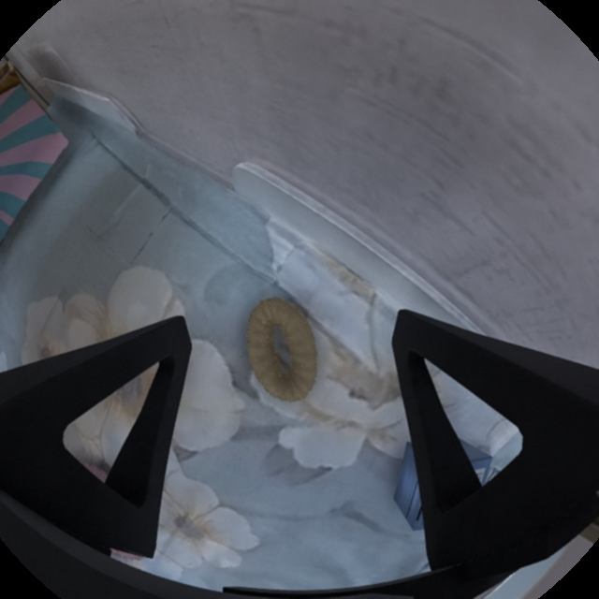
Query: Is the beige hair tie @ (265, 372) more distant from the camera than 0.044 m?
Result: Yes
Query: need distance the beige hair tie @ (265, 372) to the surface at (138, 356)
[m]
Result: 0.061 m
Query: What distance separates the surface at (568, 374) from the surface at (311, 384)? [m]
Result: 0.098 m
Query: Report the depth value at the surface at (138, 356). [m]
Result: 0.057 m
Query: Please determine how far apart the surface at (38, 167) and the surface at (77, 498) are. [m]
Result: 0.253 m
